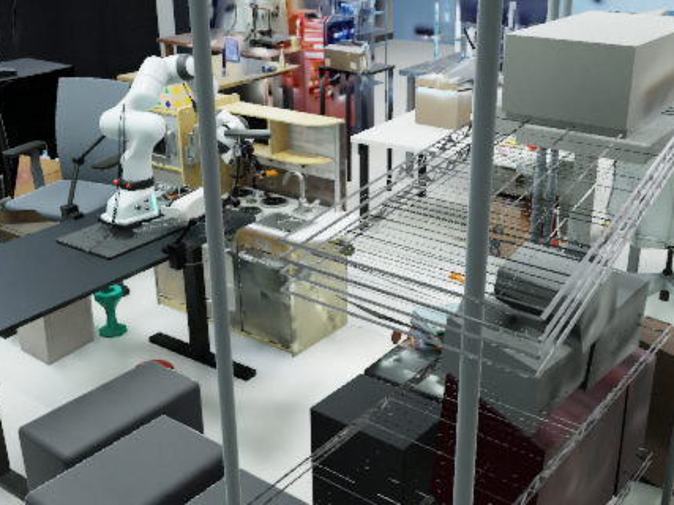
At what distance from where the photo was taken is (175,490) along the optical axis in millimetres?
2417

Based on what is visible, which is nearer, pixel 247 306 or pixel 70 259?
pixel 70 259

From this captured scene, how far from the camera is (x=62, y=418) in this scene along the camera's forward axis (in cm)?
269.0

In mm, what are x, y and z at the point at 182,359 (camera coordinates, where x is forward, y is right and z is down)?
(3795, -682, 470)

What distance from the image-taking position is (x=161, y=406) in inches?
108.95

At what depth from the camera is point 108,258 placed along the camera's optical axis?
302.5 centimetres

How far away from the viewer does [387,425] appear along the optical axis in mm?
2521

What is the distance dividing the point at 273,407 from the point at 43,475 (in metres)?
1.027

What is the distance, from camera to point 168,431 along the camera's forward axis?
2654mm

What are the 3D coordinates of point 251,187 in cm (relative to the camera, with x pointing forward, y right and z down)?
(417.2, -41.3, -31.8)

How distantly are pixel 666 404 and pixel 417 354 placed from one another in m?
0.818

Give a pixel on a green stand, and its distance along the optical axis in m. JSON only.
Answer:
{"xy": [108, 303], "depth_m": 3.925}

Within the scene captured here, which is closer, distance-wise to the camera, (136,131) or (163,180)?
(136,131)

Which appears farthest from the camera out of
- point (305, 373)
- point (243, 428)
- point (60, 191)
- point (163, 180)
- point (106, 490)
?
point (60, 191)

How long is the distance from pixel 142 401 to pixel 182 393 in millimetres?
131

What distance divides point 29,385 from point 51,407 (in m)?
0.223

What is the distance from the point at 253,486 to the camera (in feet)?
8.140

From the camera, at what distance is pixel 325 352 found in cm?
382.9
